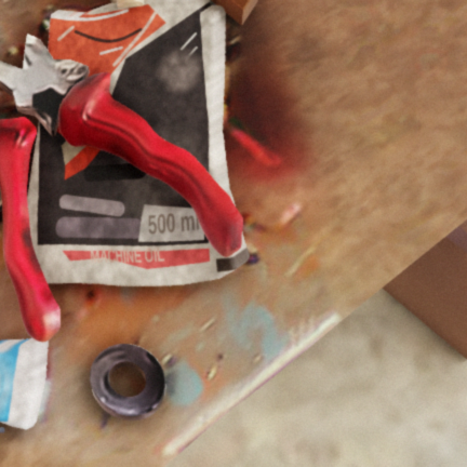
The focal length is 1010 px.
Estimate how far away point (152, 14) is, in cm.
57.2
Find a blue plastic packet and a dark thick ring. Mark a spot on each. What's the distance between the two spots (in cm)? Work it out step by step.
Blue plastic packet: at (16, 365), depth ≈ 48.9 cm
Dark thick ring: at (130, 358), depth ≈ 48.8 cm
Gap in the image plane ≈ 5.5 cm
Depth gap = 48.9 - 48.8 = 0.1 cm
Total distance = √(gap in the image plane² + depth gap²) = √(5.5² + 0.1²) = 5.5 cm
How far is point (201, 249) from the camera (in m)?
0.507
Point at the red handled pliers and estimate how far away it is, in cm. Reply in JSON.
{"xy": [94, 108], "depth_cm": 52.4}
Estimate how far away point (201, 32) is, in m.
0.565
